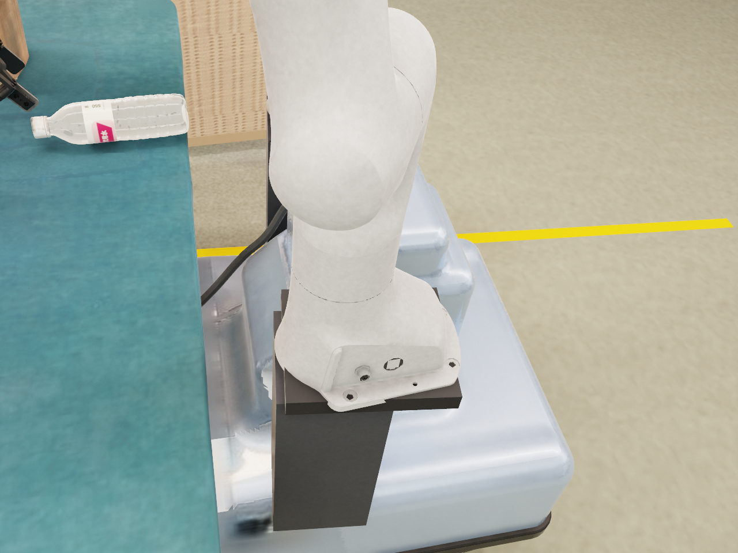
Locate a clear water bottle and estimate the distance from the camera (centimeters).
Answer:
[104,121], 107.2 centimeters

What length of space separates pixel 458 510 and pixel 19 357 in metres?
0.733

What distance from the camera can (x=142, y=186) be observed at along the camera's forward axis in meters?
1.058

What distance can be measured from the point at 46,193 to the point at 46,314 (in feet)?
0.751

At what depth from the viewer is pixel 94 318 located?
885 millimetres

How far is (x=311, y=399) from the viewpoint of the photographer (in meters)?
0.813

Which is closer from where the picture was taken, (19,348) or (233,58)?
(19,348)

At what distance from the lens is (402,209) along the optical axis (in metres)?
0.704

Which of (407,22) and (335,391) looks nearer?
(407,22)

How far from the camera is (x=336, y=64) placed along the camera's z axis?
0.530m

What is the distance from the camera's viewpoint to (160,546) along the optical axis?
70.6 centimetres

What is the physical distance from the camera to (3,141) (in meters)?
1.094

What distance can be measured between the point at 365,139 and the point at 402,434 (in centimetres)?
78.9

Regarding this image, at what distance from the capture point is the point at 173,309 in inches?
35.76

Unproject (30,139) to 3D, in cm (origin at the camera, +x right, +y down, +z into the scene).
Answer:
(-51.5, -20.9, 110.4)

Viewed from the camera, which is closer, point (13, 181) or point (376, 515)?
point (13, 181)

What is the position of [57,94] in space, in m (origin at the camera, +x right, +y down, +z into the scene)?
(-0.510, -0.298, 1.188)

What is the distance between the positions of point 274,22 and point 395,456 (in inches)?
32.57
